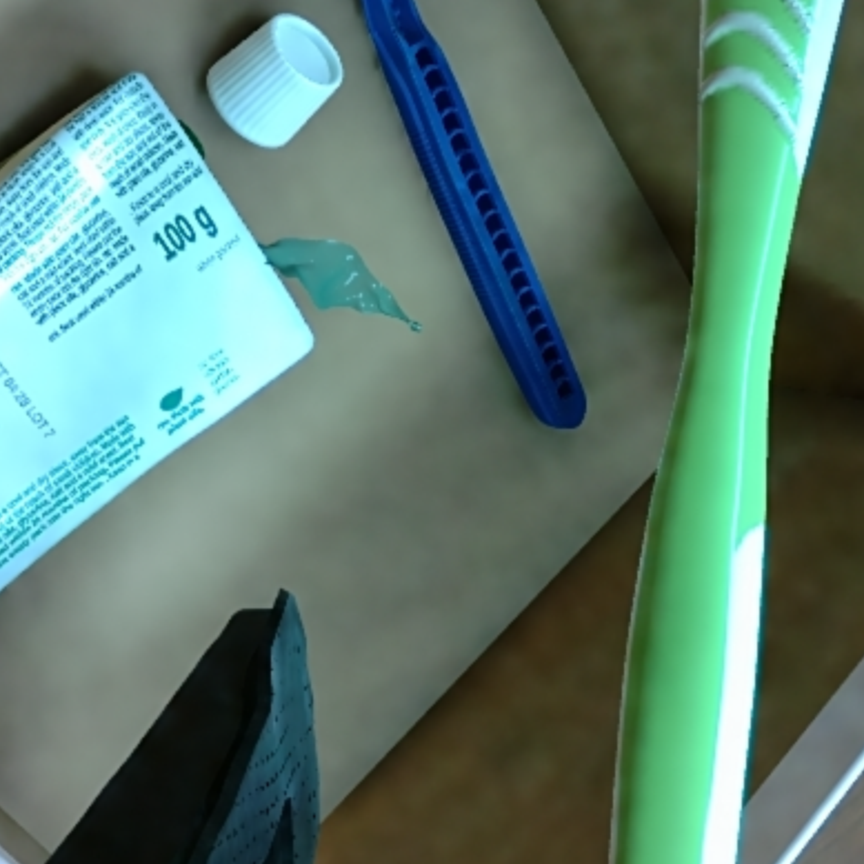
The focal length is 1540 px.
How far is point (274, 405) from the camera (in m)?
0.29
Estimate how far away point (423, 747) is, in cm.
31.7
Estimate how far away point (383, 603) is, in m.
0.32
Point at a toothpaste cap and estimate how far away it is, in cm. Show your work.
Pixel: (265, 81)
Opposite edges: (228, 125), (320, 33)
Apparent size = √((320 − 228)² + (125 − 33)²) = 130 px
Real size ≈ 2.3 cm
Depth = focal length × real size / apparent size = 1540 × 2.3 / 130 = 27.2 cm
